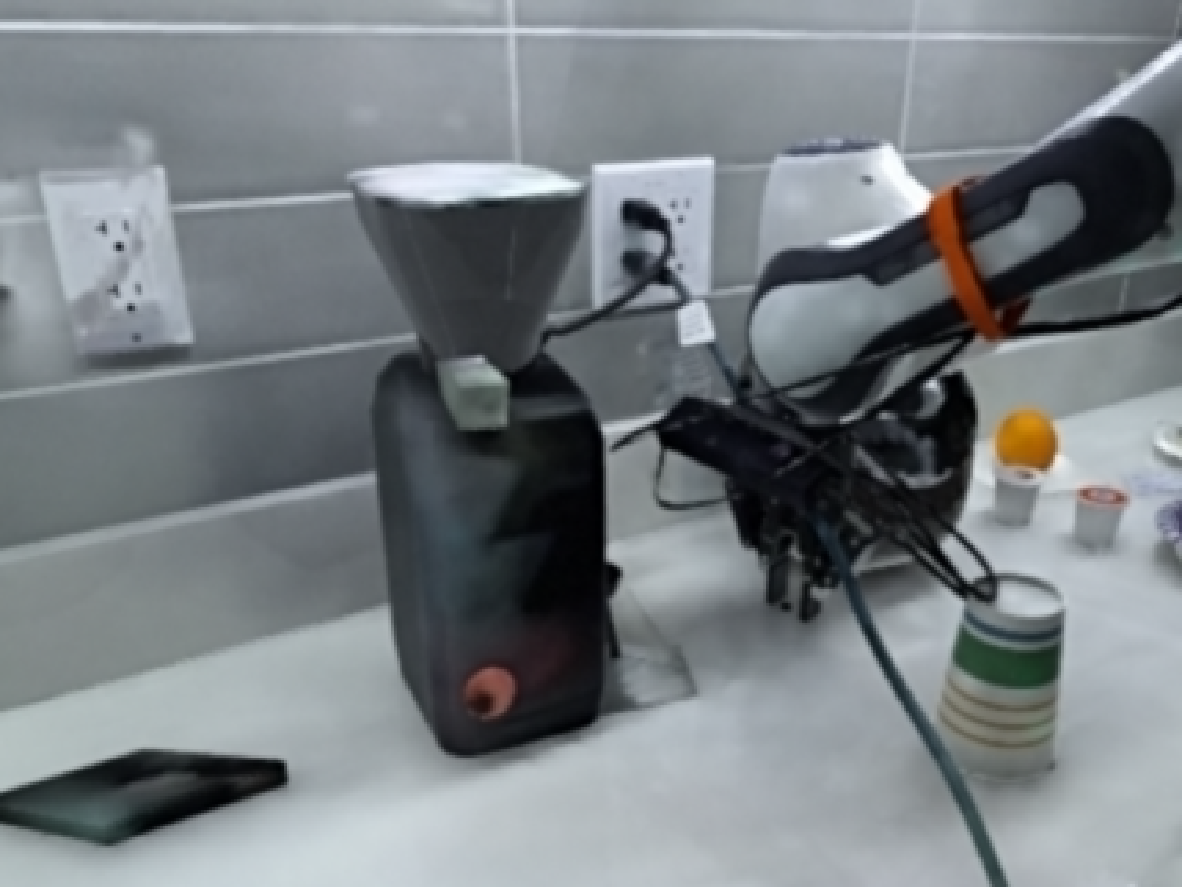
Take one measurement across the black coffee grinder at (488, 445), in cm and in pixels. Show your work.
Real size: about 33.0 cm
Edges: (471, 207), (510, 749)
Apparent size = sqrt((510 - 471)^2 + (749 - 207)^2) = 543 px
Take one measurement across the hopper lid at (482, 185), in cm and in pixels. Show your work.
Real size: about 13.3 cm
Edges: (349, 185), (589, 185)
Apparent size = 589 - 349 = 240 px
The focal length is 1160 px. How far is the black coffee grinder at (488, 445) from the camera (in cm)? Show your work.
Depth = focal length * real size / apparent size = 1160 * 33.0 / 543 = 70.5 cm
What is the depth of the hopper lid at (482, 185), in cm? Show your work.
Depth = focal length * real size / apparent size = 1160 * 13.3 / 240 = 64.3 cm
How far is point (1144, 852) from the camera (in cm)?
68.3
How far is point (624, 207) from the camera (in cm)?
90.9
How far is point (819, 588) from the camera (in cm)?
88.8
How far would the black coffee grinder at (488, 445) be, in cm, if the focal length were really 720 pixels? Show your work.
Depth = focal length * real size / apparent size = 720 * 33.0 / 543 = 43.8 cm
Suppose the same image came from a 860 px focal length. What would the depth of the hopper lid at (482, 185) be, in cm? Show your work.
Depth = focal length * real size / apparent size = 860 * 13.3 / 240 = 47.7 cm
